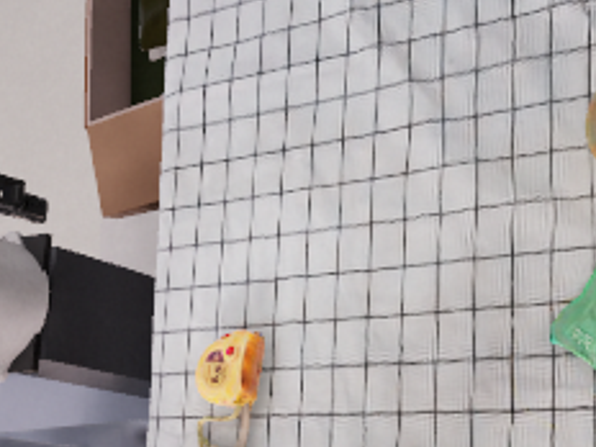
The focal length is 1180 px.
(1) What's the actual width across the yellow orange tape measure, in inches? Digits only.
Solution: 2.7
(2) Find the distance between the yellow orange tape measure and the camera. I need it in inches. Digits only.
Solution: 46.7
